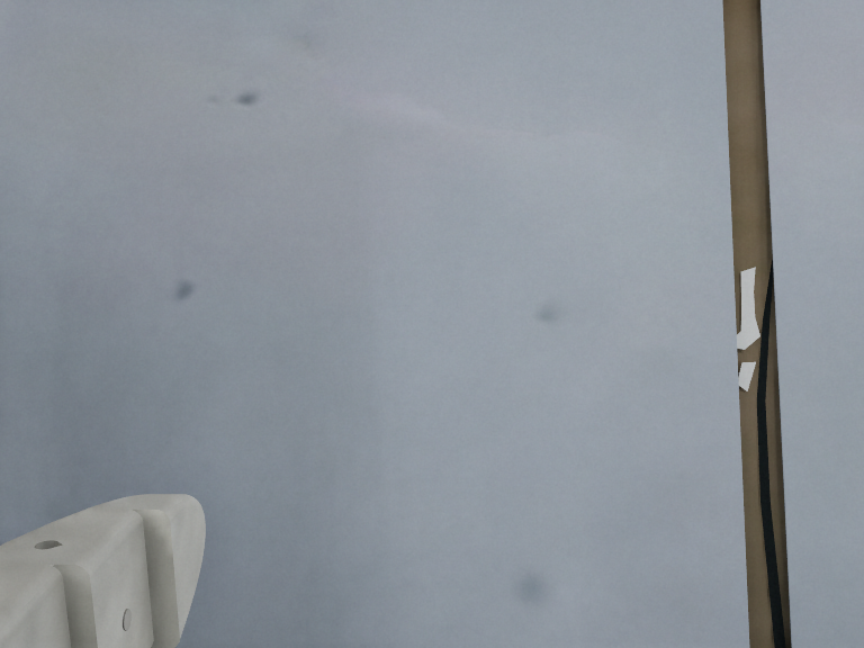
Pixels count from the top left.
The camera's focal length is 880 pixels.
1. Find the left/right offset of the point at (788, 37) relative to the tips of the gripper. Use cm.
Right 6.9 cm
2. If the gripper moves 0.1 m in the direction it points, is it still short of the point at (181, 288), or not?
No
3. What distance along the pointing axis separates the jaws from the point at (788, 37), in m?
0.100 m
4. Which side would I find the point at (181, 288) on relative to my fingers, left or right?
Left
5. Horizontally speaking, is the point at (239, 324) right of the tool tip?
No
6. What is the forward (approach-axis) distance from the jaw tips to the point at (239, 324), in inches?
3.0 in
